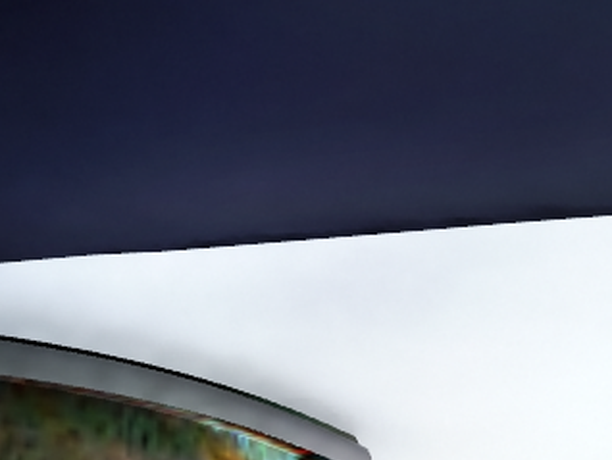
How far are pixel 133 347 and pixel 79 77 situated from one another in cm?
6.9

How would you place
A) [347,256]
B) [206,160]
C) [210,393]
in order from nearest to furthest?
[206,160] → [347,256] → [210,393]

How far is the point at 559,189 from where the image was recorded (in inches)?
6.37

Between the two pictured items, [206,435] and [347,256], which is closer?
[347,256]

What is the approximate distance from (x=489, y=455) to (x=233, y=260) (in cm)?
10.6

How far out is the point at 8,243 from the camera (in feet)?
0.516

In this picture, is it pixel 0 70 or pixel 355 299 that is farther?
pixel 355 299

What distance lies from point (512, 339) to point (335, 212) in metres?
0.056

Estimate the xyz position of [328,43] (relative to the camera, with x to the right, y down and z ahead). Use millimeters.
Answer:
(3, -22, 130)

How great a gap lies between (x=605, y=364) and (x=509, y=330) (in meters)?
0.029

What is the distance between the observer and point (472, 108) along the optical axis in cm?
14.4

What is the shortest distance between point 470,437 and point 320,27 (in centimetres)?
13.3

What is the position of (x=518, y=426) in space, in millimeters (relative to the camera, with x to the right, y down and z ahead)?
(46, 42, 234)

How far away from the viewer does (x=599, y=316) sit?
0.638 feet

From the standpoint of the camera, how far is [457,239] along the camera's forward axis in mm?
167

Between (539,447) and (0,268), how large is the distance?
136 mm

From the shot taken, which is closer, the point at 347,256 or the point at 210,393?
the point at 347,256

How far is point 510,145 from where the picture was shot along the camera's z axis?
15.1cm

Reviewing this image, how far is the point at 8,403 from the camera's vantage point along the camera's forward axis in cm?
17.9

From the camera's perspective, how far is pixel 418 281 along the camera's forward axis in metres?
0.177

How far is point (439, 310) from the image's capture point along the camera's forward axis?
0.187 metres

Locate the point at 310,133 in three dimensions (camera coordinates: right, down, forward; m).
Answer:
(0.001, -0.013, 0.144)

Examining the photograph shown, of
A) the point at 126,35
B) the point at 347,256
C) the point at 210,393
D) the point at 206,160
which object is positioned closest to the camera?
the point at 126,35
